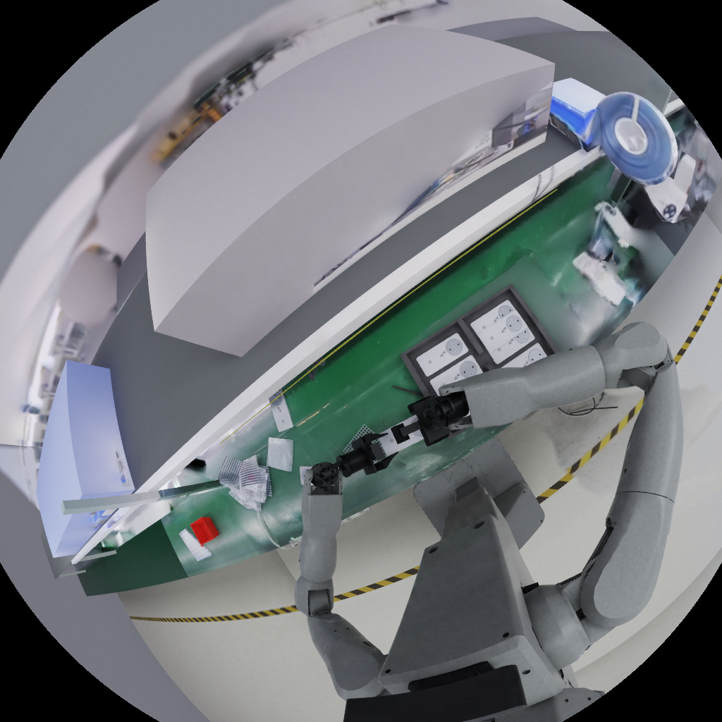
- Need to know if the dark grey tray @ <417, 375> is further from the camera than the point at <620, 405>.
- No.
- Please tell me the depth of the white rectangular panel @ <490, 339> as seen from the camera. Round it.
- 83 cm, roughly.
- Next: the point at <354, 455> or the point at <531, 571>, which is closer to the camera?
- It looks like the point at <354, 455> is nearer.
- Need depth of the point at <408, 538> from the camera. Round it.
- Roughly 147 cm.
